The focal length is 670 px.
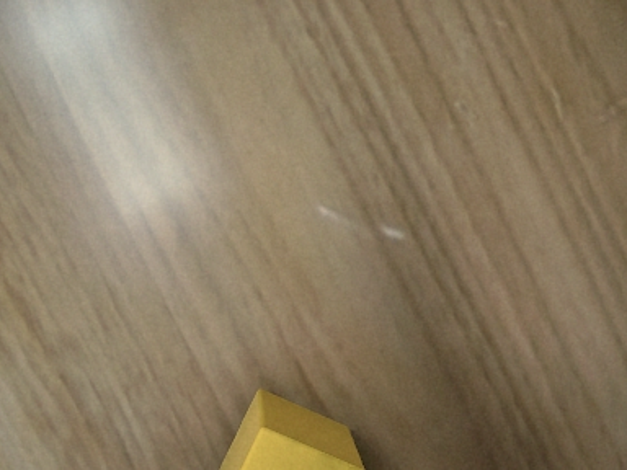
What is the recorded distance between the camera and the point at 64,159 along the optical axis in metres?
0.163

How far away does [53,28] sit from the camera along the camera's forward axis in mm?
160

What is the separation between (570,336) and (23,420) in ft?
0.478

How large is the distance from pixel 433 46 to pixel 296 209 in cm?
5.4

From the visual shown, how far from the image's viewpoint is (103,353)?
0.170 meters

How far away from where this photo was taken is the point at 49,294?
6.56 inches

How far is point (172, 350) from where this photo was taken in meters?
0.172

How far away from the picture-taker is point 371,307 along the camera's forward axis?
176 mm

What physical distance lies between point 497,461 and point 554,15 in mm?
118

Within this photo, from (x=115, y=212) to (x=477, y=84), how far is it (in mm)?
97

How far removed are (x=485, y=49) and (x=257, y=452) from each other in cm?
11.3

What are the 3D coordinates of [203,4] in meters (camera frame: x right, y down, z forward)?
(-0.027, -0.057, 0.163)

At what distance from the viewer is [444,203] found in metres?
0.175

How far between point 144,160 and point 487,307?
0.097 m

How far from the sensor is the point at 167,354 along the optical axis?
0.172 m

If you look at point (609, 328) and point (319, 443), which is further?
point (609, 328)

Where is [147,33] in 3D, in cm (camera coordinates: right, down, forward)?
(-4.1, -4.9, 16.2)

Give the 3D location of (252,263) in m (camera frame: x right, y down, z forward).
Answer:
(-0.016, 0.007, 0.171)

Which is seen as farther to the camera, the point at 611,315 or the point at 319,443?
the point at 611,315

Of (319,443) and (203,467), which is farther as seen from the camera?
(203,467)

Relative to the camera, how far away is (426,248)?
17.6 centimetres
